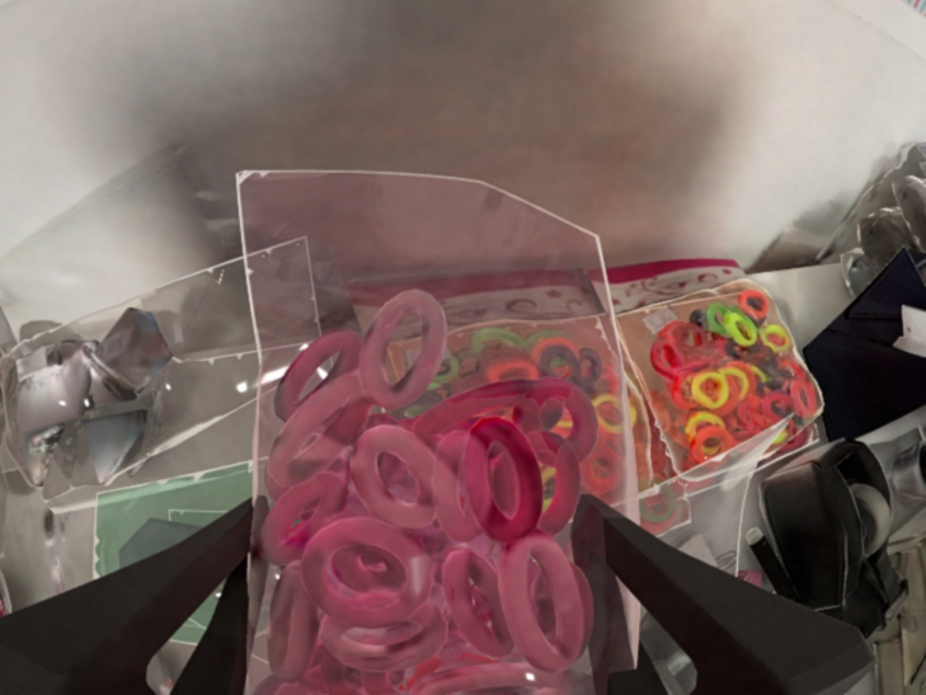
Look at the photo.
**Question:** Shift needed to aim at the black tape dispenser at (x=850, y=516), excluding any forward motion?
(A) 7.5 in left and 1.8 in down
(B) 7.5 in right and 1.8 in down
(C) 7.5 in left and 1.8 in up
(D) 7.5 in right and 1.8 in up
**Answer:** B

**Question:** How far ahead of the fingertips is the black tape dispenser, measured along the gripper's pointing direction? I need it in inches.
**Answer:** 0.5 in

**Question:** Fingertips to the bagged silvery bow at (x=164, y=343): how far?
(A) 19.1 in
(B) 6.9 in
(C) 11.5 in
(D) 4.2 in
**Answer:** D

